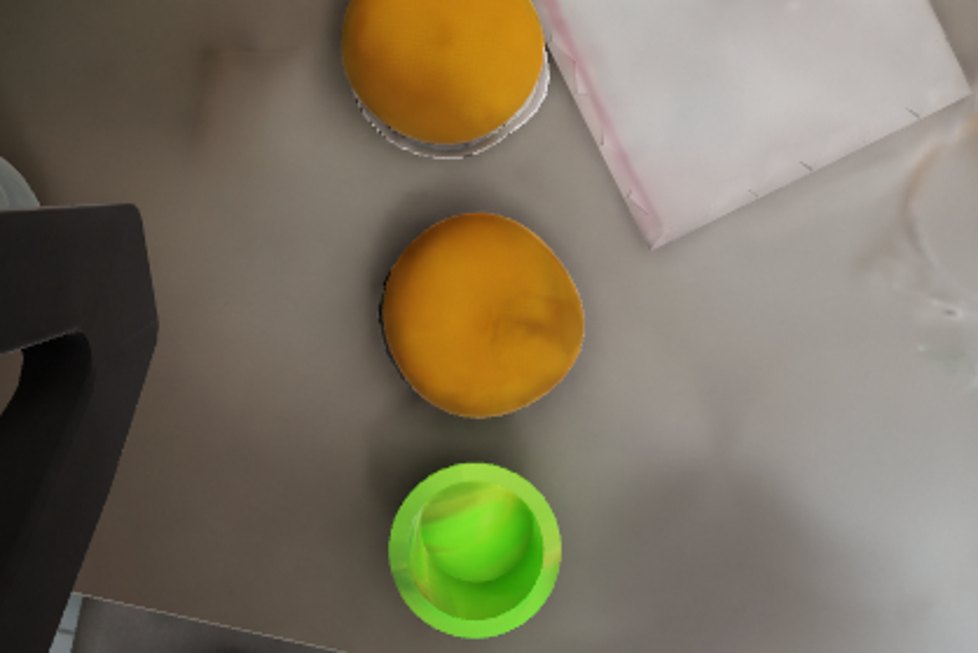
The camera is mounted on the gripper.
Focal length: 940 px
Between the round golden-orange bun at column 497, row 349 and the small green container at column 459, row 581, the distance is 11.1cm.
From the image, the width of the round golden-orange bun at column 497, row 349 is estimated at 8.6cm.
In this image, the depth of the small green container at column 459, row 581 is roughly 41.8cm.
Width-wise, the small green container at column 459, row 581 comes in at 7.0cm.
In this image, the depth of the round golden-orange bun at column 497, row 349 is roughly 39.3cm.
